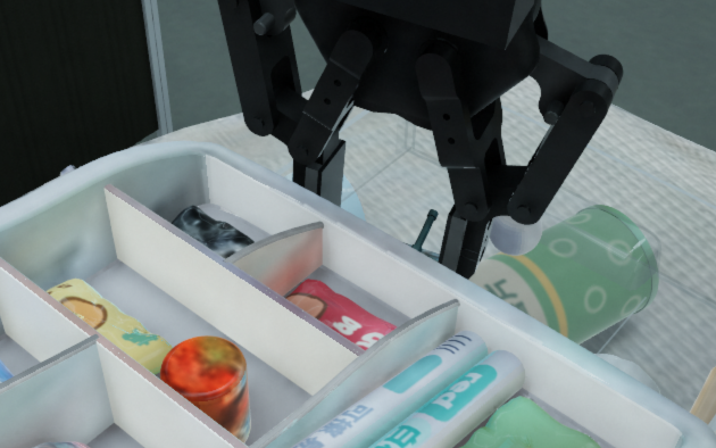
> depth from camera for the red capped marker @ <426, 437>
Give it in centimetres. Answer in JSON.
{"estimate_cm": 27.5}
> Camera-to-surface at <421, 18> range (centimetres)? Answer in JSON.
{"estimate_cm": 23.6}
> Tell me how far it is between the surface at <560, 420> and the red capped marker @ <426, 437>. Give it in centimetres. Answer in JSON.
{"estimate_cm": 5.9}
> dist the surface at <421, 18> to the surface at <89, 245> (centimetres)? Answer in JSON.
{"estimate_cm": 16.3}
> What's the distance between the surface at <110, 425> and the surface at <513, 255> (centimetres)? Answer in JSON.
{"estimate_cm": 20.3}
